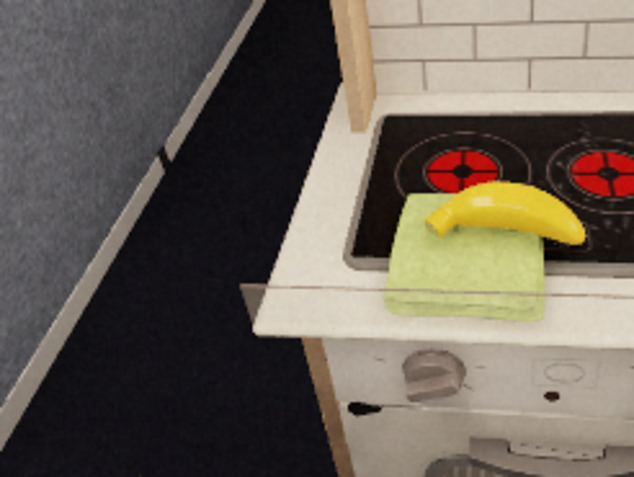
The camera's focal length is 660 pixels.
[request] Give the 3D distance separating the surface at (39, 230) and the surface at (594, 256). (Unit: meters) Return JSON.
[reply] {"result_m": 0.933}
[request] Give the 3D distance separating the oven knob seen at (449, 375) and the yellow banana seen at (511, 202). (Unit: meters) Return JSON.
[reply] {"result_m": 0.125}
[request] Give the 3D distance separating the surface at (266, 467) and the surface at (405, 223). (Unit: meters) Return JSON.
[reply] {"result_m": 0.595}
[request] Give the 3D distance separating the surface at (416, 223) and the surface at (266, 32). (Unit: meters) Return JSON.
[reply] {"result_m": 1.647}
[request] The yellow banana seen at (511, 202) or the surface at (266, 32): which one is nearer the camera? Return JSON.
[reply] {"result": "yellow banana seen at (511, 202)"}
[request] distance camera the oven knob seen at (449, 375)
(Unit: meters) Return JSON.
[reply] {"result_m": 0.456}
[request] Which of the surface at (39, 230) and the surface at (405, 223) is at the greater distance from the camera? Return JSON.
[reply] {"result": "surface at (39, 230)"}
